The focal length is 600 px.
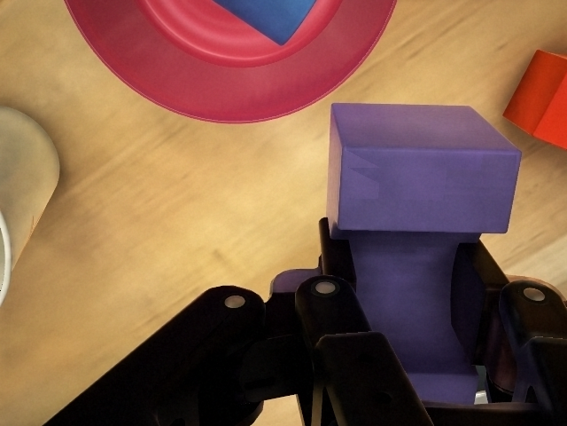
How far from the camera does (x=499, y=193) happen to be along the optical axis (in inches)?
4.92

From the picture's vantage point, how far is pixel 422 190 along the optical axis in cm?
12.5

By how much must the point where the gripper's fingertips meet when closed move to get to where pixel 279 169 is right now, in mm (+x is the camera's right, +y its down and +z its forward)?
(-32, -32, 136)

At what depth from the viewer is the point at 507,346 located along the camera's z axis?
12.3 centimetres

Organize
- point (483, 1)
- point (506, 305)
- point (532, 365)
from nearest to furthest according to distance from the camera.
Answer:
point (532, 365) < point (506, 305) < point (483, 1)

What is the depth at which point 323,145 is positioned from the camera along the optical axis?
0.300 m

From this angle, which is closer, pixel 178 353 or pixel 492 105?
pixel 178 353

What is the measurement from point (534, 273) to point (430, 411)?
267mm

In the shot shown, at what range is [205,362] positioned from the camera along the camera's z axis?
0.102 meters

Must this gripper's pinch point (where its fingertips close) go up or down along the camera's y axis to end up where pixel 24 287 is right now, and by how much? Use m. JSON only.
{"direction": "down", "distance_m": 0.031}

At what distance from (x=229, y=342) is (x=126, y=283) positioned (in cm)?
23.3

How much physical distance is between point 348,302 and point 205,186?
0.200 m

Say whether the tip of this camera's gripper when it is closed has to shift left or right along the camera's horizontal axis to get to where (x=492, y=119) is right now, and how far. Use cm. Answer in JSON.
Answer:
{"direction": "right", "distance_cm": 7.4}

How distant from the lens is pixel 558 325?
11.2cm

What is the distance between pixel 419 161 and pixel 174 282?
0.229 m

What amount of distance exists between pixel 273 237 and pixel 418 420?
23.9 cm

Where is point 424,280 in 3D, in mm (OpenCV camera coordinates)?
(37, 18, 155)

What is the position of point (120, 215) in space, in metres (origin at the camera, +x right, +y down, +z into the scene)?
(-0.085, 0.001, 0.312)

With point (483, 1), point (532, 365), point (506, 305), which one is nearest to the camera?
point (532, 365)

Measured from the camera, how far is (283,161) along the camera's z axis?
302 mm

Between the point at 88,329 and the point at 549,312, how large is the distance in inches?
11.03

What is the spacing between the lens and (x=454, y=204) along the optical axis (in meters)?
0.126

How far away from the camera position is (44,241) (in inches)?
12.46

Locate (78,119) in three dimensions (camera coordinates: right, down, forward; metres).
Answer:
(-0.100, -0.046, 0.291)

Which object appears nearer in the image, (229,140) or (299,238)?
(229,140)

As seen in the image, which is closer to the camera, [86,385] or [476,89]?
[476,89]

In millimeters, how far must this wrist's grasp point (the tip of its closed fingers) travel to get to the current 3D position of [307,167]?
141
